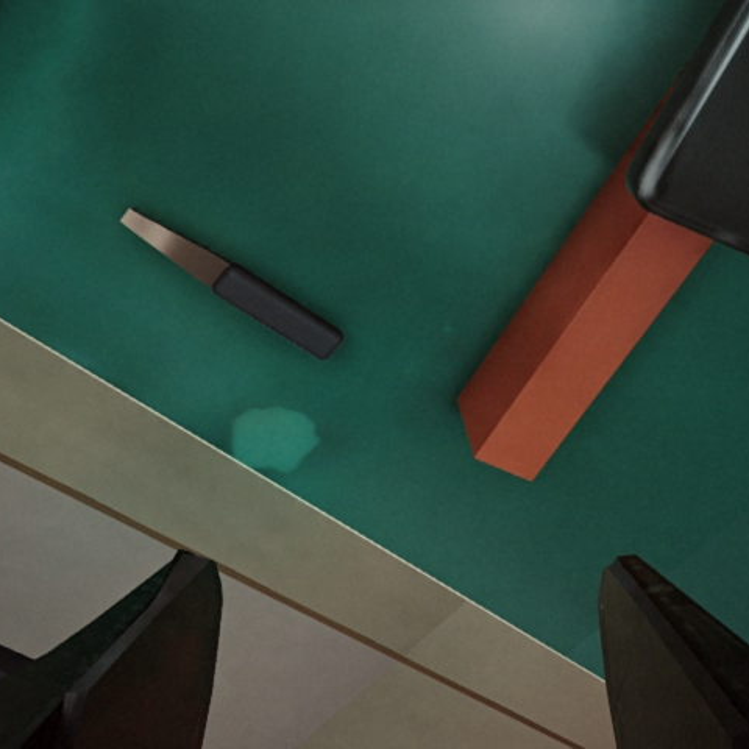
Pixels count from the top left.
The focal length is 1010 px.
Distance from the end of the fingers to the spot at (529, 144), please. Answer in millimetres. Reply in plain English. The straight-line distance between the gripper tips and the spot at (529, 144) is 219 millimeters.
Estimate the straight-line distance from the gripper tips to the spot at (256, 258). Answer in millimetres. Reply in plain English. The spot at (256, 258) is located 217 millimeters from the end effector's fingertips.
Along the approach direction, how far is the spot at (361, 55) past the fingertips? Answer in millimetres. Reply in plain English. The fingertips would draw level with the spot at (361, 55) after a forward move of 205 millimeters.
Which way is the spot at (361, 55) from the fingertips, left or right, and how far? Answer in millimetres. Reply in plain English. The left/right displacement of the spot at (361, 55) relative to the tool tip is 16 millimeters to the left.
